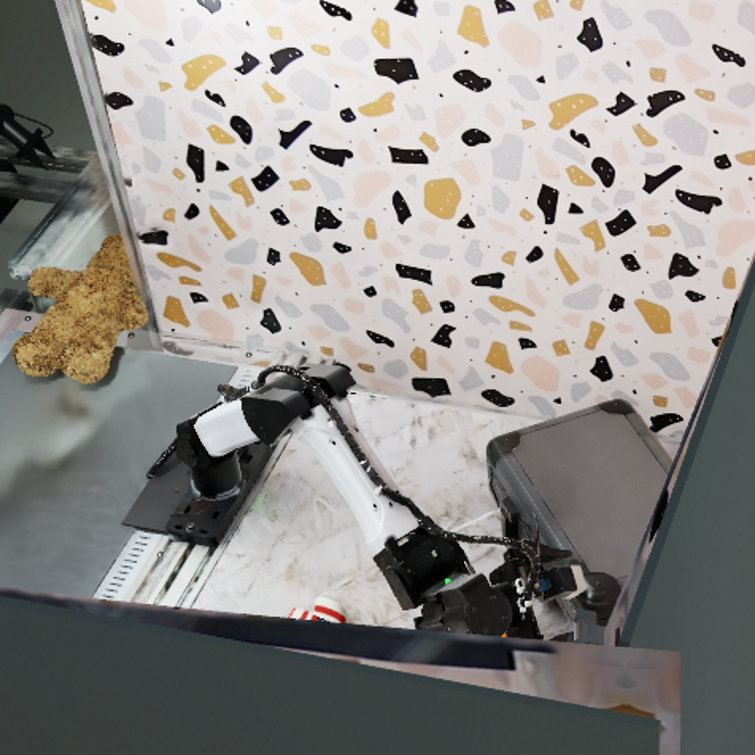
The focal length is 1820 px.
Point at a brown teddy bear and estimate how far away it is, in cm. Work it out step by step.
Location: (73, 318)
Edge pixels: (22, 335), (141, 295)
Size in pixels = sqrt((141 - 22)**2 + (335 - 295)**2) = 126 px
Actual size ~ 18.0 cm
Distance from the camera = focal length * actual size / size in pixels = 1820 * 18.0 / 126 = 260.0 cm
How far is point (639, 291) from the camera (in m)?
2.439
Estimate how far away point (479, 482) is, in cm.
246.9
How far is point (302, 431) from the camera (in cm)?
206.6
